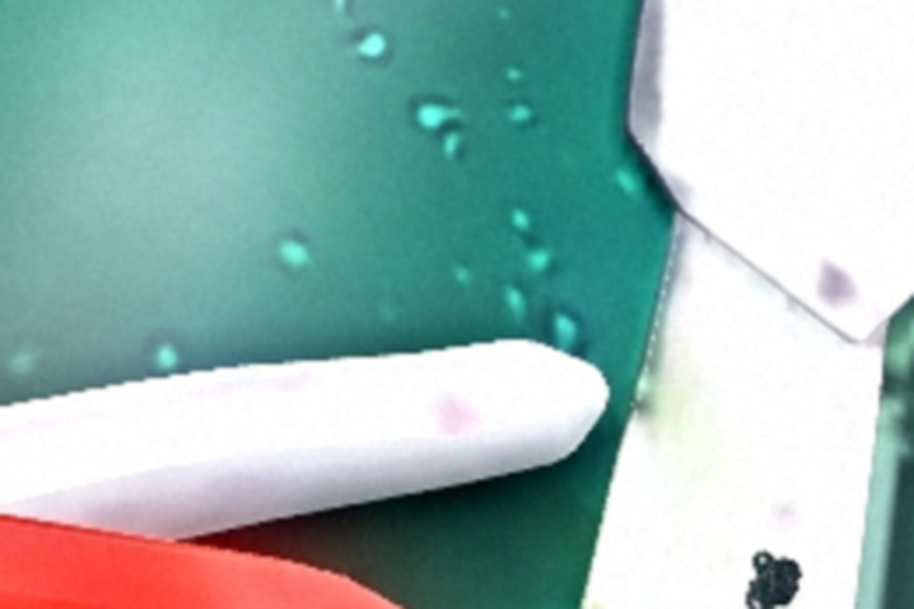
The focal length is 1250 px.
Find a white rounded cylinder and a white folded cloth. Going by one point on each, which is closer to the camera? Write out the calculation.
White rounded cylinder: pixel (365, 421), depth ≈ 19.3 cm
White folded cloth: pixel (810, 173), depth ≈ 28.1 cm
Depths: 19.3 < 28.1
Answer: white rounded cylinder
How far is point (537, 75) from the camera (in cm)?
27.5
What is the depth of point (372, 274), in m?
0.240
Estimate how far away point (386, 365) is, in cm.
20.4
